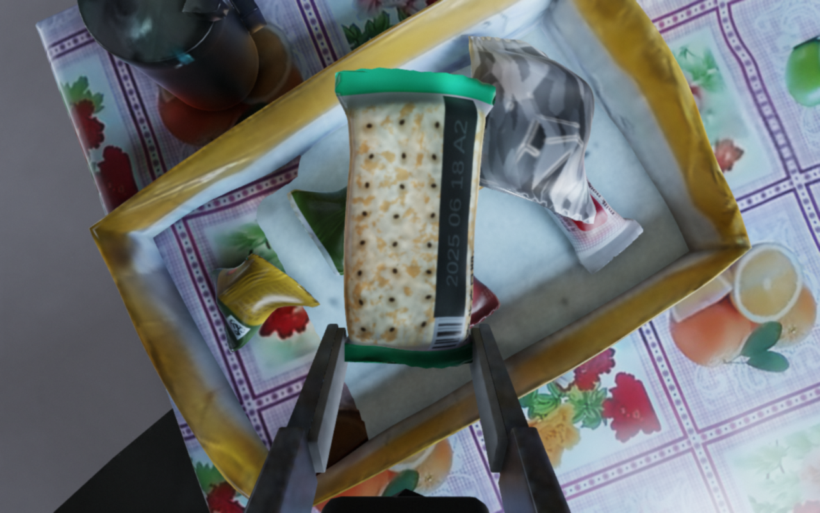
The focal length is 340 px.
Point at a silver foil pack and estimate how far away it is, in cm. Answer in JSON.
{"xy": [546, 140], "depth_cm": 17.1}
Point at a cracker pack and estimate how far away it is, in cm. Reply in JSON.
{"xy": [399, 165], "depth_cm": 12.0}
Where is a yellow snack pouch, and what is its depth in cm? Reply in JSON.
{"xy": [251, 285], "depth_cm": 18.9}
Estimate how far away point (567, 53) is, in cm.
21.2
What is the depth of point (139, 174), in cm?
21.3
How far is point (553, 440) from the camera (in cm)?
21.3
